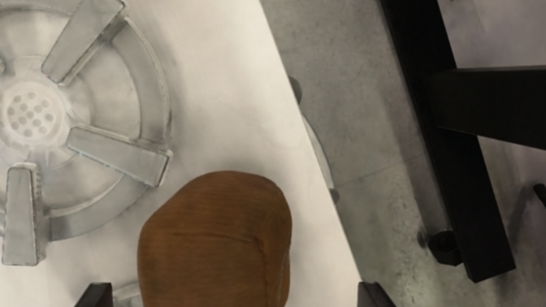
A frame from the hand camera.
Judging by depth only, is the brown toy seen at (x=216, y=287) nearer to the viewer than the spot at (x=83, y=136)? Yes
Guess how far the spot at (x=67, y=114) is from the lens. Close to 17.8 cm.
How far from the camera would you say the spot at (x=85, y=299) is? Looks like 11.9 cm.
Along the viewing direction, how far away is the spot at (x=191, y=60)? 19.1 cm, roughly.
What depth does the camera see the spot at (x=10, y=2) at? Close to 16.5 cm.
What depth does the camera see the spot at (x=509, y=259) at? Approximately 65.6 cm.
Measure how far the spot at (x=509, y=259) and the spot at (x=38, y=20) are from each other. About 71.6 cm, straight-line.
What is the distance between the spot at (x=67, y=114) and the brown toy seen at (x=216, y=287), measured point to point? 11.1 cm or so.
